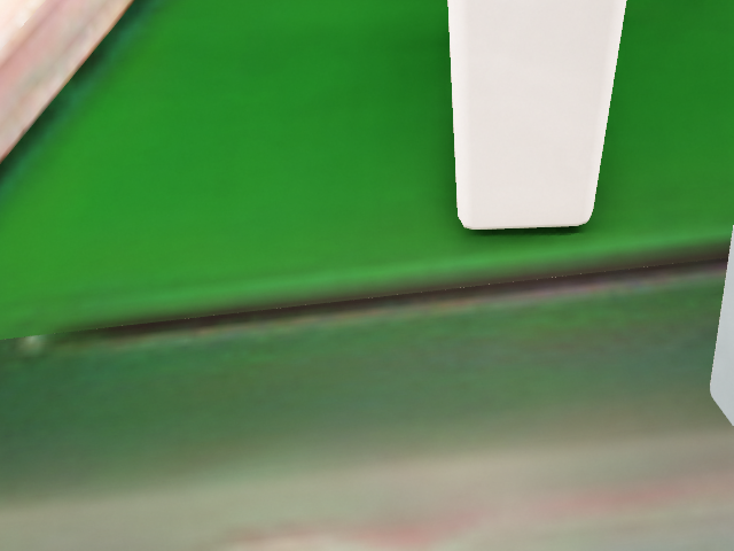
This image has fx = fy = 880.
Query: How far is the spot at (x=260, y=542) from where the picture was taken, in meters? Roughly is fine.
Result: 0.14 m.
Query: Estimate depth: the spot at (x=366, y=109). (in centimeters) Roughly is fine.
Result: That's 20 cm.
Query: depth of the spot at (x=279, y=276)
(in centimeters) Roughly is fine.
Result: The depth is 18 cm.
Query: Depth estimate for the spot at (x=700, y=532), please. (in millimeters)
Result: Its depth is about 137 mm.
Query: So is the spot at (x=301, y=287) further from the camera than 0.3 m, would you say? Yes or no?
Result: no
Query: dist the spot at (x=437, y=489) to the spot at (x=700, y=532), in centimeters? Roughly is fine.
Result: I get 4 cm.
